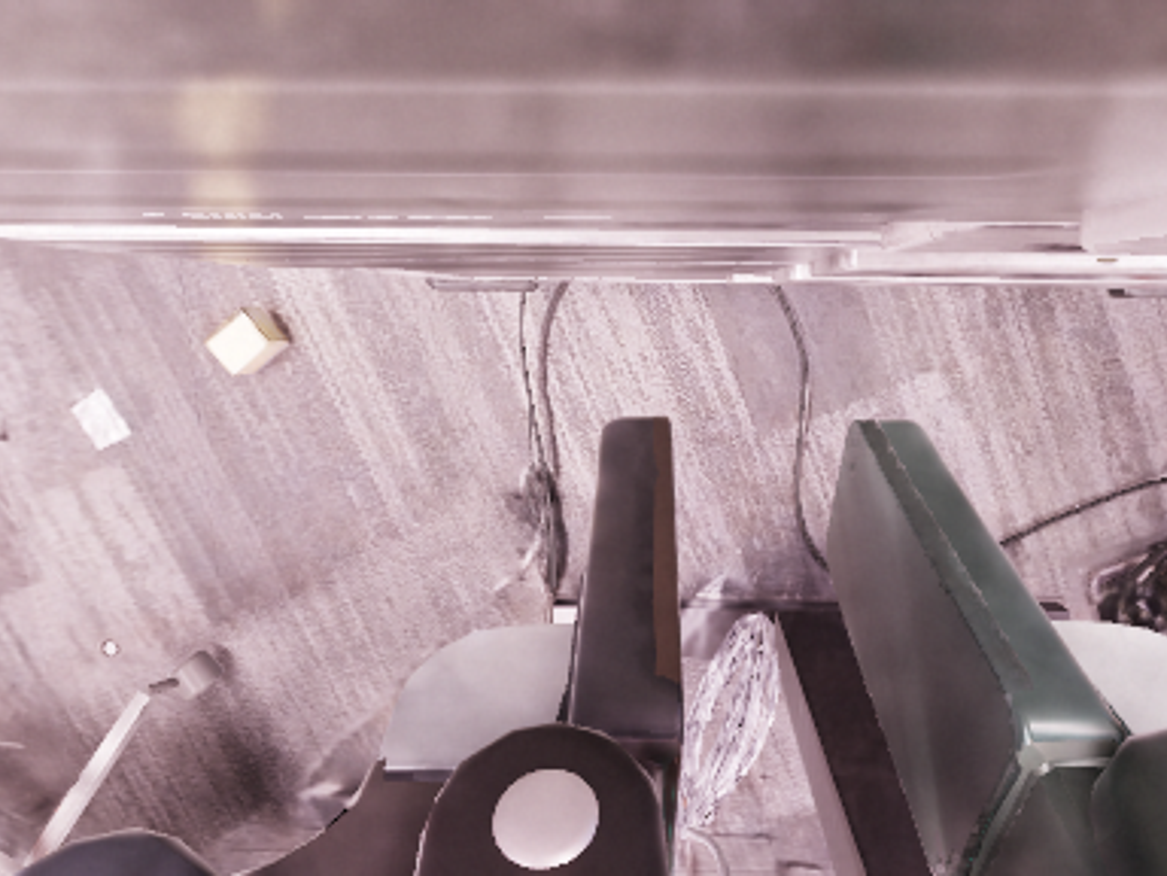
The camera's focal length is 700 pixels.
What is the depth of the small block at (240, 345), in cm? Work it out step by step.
Physical size ≈ 7.2 cm
Endpoints: (222, 361), (270, 319)
Size in pixels = √((270 − 222)² + (361 − 319)²) = 64 px
Depth = focal length × physical size / size in pixels = 700 × 7.2 / 64 = 78.8 cm
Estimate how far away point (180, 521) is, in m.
0.889
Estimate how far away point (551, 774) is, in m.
0.036
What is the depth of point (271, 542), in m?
0.892
